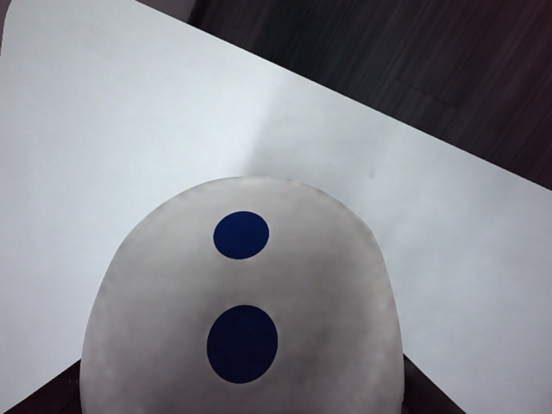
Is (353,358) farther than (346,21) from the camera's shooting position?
No

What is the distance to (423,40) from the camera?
73.4 cm

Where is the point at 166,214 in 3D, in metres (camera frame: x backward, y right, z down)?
(-0.085, -0.034, 0.002)

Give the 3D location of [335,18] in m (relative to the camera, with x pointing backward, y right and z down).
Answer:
(-0.767, 0.167, -0.532)

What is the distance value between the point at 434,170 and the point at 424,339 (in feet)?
0.36

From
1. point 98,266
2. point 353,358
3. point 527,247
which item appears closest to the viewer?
point 353,358

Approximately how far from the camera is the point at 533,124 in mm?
712

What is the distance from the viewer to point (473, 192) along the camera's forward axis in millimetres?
162

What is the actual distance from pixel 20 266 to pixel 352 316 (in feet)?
0.94

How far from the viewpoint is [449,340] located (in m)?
0.17

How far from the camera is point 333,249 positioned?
0.08m

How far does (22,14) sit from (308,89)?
0.724 ft

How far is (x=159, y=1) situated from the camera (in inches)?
26.57

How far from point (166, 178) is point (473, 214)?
0.20 meters

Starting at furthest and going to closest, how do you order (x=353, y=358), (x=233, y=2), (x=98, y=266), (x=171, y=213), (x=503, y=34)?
(x=233, y=2) > (x=503, y=34) > (x=98, y=266) > (x=171, y=213) > (x=353, y=358)

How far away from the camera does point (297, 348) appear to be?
62 millimetres

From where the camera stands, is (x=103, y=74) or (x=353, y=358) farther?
(x=103, y=74)

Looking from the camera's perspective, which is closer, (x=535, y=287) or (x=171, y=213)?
(x=171, y=213)

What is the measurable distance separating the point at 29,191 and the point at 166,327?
0.23m

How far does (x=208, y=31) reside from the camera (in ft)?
2.74

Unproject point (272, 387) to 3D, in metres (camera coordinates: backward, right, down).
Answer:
(-0.058, -0.001, 0.038)

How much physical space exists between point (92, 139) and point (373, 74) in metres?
0.77

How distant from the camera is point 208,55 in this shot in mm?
180
